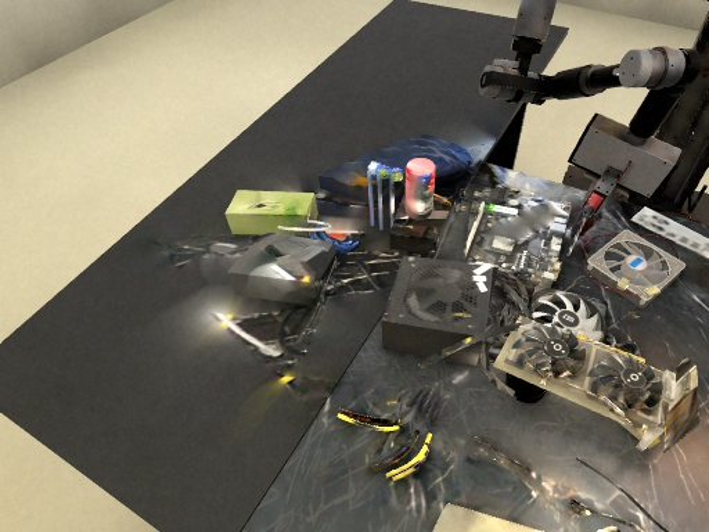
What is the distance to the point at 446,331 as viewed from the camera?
0.787 metres

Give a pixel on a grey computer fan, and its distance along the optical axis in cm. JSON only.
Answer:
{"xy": [654, 276], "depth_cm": 91.4}

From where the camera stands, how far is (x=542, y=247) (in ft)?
3.229

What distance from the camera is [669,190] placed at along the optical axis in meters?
1.457

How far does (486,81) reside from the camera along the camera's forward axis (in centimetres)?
103.2

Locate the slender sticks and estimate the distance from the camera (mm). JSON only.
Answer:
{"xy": [398, 173], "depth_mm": 923}

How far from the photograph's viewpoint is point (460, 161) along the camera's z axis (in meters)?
1.149

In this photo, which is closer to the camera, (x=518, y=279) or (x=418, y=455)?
(x=418, y=455)

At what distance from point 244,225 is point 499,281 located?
1.677 ft

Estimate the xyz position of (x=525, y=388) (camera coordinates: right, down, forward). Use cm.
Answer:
(25.3, 18.1, 76.4)

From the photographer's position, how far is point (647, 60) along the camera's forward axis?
0.704 metres

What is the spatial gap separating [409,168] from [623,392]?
1.641 ft

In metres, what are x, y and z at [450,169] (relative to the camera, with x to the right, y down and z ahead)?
(0.208, -0.208, 1.116)

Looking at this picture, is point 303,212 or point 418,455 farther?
point 303,212

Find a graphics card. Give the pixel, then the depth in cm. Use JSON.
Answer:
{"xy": [630, 391], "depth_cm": 70.4}

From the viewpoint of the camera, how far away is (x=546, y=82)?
102.3cm

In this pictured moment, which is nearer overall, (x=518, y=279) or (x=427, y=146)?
(x=518, y=279)

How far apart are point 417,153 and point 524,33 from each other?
0.308 m

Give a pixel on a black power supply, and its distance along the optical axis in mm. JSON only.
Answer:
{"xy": [450, 295], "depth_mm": 829}

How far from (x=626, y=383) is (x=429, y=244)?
41.4cm

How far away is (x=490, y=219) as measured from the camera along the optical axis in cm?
104.0
